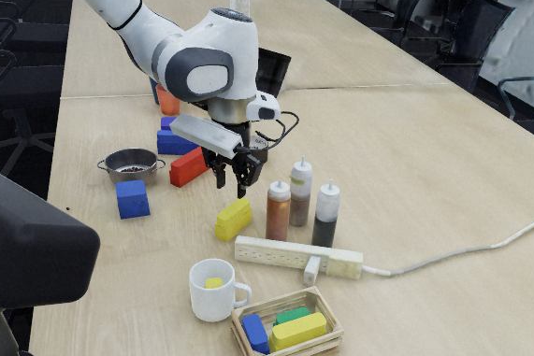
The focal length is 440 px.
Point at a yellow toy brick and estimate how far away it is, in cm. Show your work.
Position in the image: (227, 220)
Endpoints: (215, 234), (249, 205)
Size in pixels = √((249 − 215)² + (234 − 205)²) = 45 px
Actual size ≈ 10.0 cm
Distance from the camera = focal length × actual size / size in pixels = 440 × 10.0 / 45 = 97.8 cm
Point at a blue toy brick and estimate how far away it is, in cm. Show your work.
Position in the image: (126, 198)
Endpoints: (130, 181), (135, 217)
Size in pixels = √((135 − 130)² + (217 − 181)²) = 36 px
Actual size ≈ 8.2 cm
Distance from the camera = focal length × actual size / size in pixels = 440 × 8.2 / 36 = 100.2 cm
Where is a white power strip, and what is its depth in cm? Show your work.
Position in the image: (269, 253)
Endpoints: (234, 248), (361, 266)
Size in pixels = √((361 − 234)² + (266 − 248)²) = 128 px
Actual size ≈ 26.1 cm
Distance from the camera = focal length × actual size / size in pixels = 440 × 26.1 / 128 = 89.7 cm
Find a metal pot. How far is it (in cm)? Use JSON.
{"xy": [121, 162], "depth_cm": 112.5}
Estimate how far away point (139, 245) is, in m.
0.928
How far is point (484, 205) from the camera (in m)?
1.202
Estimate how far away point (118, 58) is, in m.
1.757
